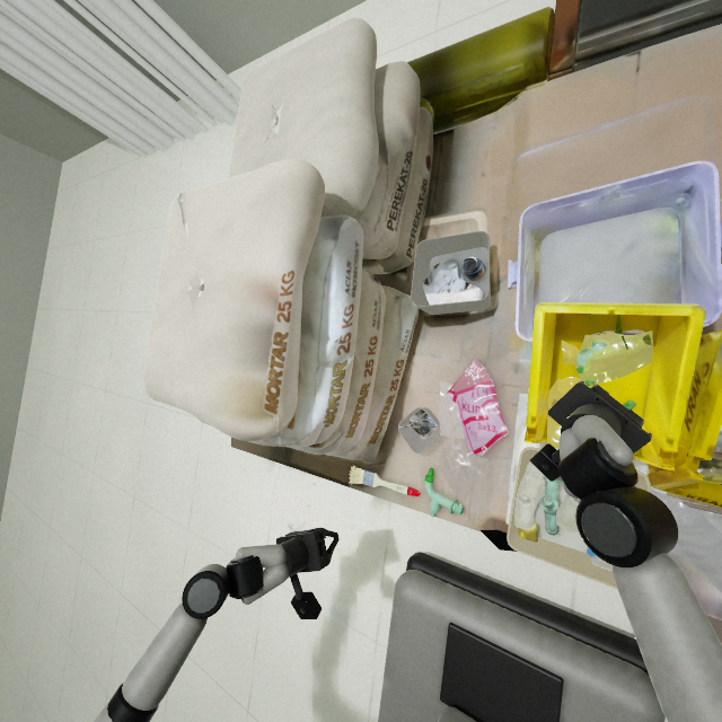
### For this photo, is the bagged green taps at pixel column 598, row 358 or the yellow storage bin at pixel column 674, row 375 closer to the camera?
The yellow storage bin.

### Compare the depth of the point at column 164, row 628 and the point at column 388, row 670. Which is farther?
The point at column 388, row 670.

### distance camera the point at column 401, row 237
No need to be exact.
Approx. 0.85m.

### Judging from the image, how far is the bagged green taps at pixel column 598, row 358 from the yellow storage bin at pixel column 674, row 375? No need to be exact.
Approx. 0.10m.

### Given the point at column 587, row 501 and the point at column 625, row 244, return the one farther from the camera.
The point at column 625, row 244.

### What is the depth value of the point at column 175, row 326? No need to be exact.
Approx. 0.63m.

